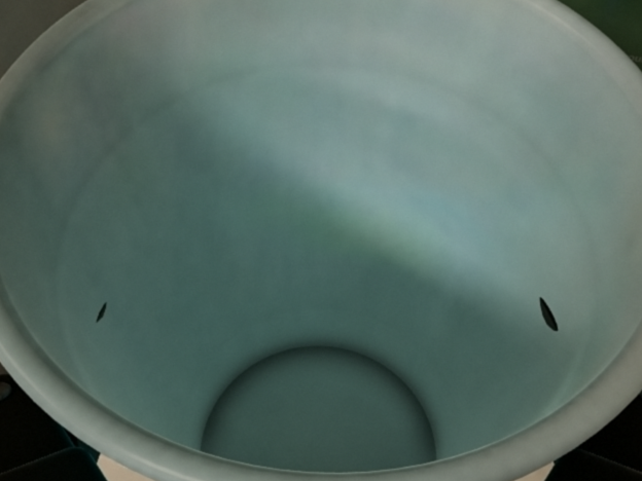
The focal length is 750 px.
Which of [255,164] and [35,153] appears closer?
[35,153]

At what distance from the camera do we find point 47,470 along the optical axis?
83mm

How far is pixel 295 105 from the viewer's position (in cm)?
14.7

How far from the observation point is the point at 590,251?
0.382ft

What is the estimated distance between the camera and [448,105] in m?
0.139

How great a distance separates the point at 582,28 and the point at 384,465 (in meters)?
0.119

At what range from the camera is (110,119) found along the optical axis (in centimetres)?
12.5

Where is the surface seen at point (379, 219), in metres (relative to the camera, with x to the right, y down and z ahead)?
(0.013, -0.005, 0.168)

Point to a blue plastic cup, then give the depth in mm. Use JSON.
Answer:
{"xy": [276, 202], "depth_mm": 165}

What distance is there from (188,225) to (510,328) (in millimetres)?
68

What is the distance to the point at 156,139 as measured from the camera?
0.135 metres

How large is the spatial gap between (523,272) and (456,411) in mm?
51

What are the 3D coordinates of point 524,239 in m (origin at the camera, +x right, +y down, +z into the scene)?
(0.037, 0.000, 0.137)

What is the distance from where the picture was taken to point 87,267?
0.408 ft

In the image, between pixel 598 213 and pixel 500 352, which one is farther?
pixel 500 352

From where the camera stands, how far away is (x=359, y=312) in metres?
0.194

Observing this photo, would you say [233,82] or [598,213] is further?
[233,82]

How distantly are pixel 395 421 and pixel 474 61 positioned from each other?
0.102m
